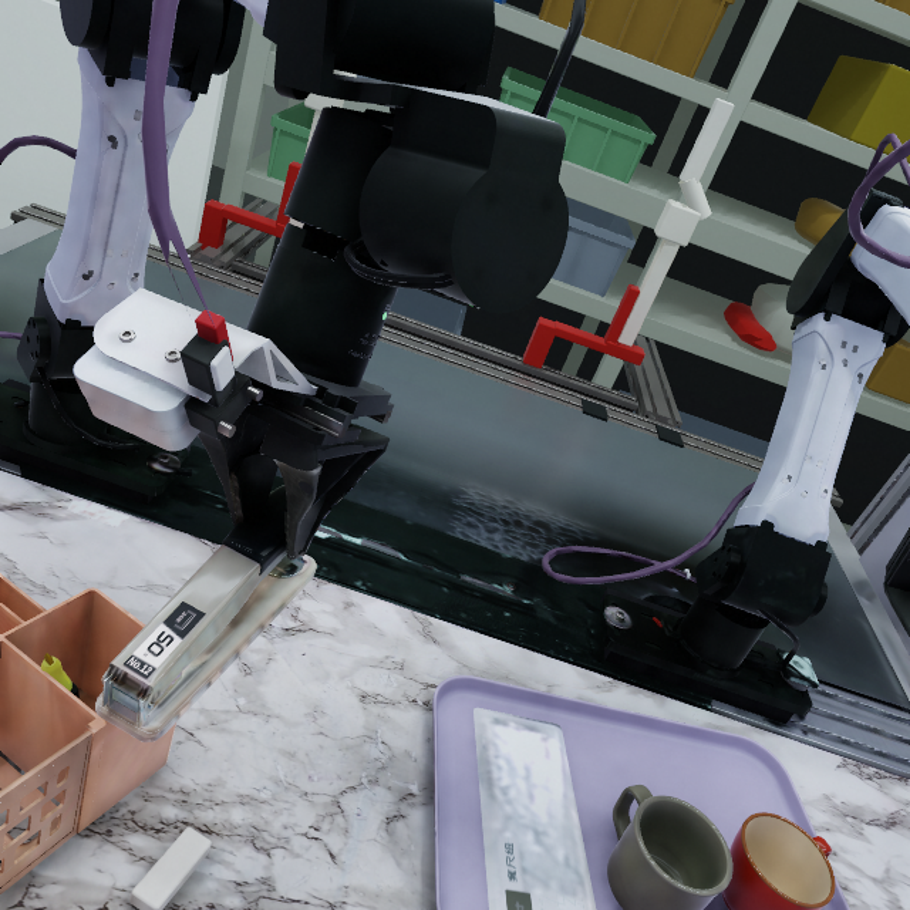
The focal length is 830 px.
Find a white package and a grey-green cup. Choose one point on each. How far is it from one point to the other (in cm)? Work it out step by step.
White package: at (525, 789), depth ≈ 58.6 cm
Grey-green cup: at (676, 841), depth ≈ 56.6 cm
Difference in the image plane ≈ 10.5 cm
Depth difference = 58.6 − 56.6 = 2.0 cm
Total distance = √(difference in the image plane² + depth difference²) = √(10.5² + 2.0²) = 10.7 cm
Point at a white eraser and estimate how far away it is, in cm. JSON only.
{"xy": [189, 859], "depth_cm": 46.3}
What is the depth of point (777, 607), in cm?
67.4
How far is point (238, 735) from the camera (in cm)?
55.4
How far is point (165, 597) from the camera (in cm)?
63.6
